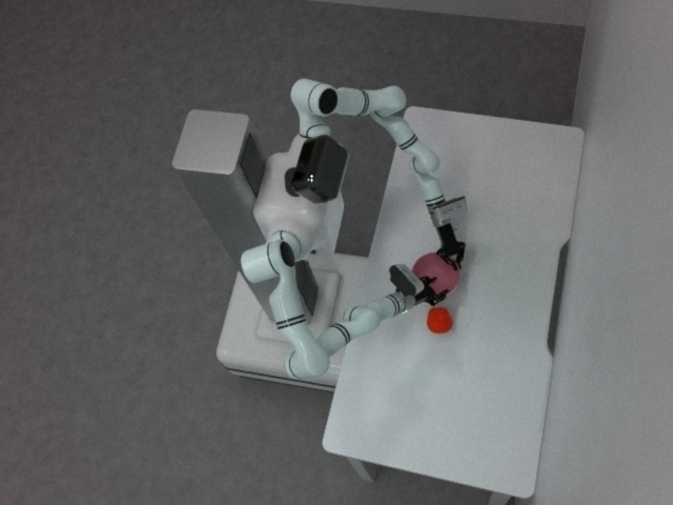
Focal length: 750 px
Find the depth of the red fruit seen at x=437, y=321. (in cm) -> 218 cm
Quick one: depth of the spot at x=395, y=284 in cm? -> 193 cm
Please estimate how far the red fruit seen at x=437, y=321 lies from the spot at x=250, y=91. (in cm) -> 191 cm
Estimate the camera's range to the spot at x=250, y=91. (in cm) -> 364 cm
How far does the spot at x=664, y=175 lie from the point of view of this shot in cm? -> 101 cm
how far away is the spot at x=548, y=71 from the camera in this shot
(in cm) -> 346 cm
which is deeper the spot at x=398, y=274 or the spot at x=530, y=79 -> The spot at x=530, y=79
